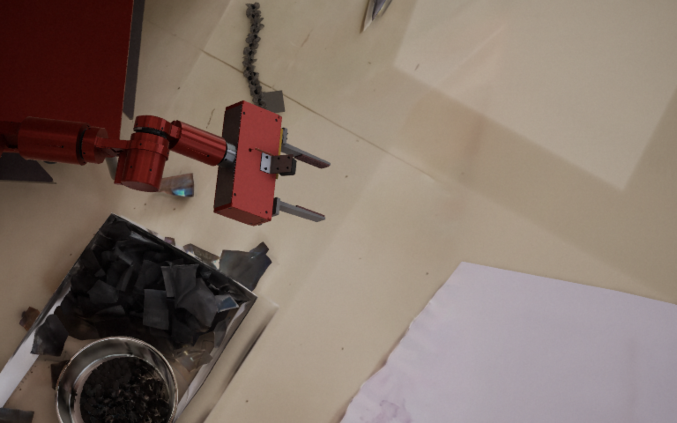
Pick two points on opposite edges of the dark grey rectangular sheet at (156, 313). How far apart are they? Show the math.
Real span ≈ 6.6 cm
Opposite edges: (156, 290), (156, 327)
Span in pixels = 327 − 290 = 37 px
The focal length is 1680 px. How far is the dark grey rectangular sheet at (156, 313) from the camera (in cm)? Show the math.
Depth = focal length × real span ÷ span in pixels = 1680 × 6.6 ÷ 37 = 299.7 cm
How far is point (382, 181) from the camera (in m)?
3.064
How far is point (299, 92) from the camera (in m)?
3.124
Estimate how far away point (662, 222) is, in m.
3.042
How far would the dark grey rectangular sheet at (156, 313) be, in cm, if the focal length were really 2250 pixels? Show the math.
Depth = focal length × real span ÷ span in pixels = 2250 × 6.6 ÷ 37 = 401.4 cm
